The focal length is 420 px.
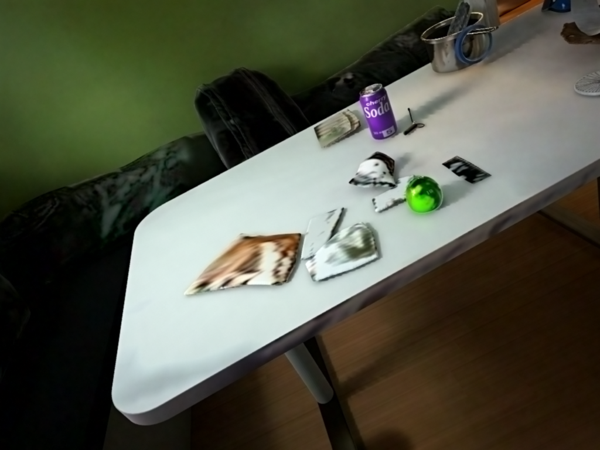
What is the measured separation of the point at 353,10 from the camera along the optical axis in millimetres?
1760

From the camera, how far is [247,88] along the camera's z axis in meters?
1.54

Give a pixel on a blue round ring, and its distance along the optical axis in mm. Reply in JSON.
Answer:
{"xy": [487, 37], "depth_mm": 1117}

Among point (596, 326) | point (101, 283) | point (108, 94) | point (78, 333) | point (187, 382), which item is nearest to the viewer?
point (187, 382)

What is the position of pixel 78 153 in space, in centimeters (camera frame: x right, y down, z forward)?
(-91.6, -29.7, 175.6)

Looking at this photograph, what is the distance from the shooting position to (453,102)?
105.3 centimetres

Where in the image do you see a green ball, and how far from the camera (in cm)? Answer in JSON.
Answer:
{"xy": [429, 191], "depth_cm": 73.3}

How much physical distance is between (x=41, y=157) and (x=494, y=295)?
1817mm

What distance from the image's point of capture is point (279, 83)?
5.976ft

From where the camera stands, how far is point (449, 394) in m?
1.25

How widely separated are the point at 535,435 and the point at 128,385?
0.99 m

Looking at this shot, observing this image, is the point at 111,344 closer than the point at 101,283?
Yes

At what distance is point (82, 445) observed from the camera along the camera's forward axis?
0.96 metres

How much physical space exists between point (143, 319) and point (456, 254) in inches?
24.06

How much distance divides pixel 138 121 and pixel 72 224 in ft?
1.60

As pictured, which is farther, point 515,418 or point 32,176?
point 32,176

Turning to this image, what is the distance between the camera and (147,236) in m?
1.17

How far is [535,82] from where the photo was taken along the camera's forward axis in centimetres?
96.3

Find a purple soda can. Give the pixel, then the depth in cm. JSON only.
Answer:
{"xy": [373, 101], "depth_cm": 98.6}

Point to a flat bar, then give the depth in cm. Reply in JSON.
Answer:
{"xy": [459, 168], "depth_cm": 81.7}

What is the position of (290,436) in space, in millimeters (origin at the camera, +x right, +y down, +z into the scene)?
(-31, 673, 1351)
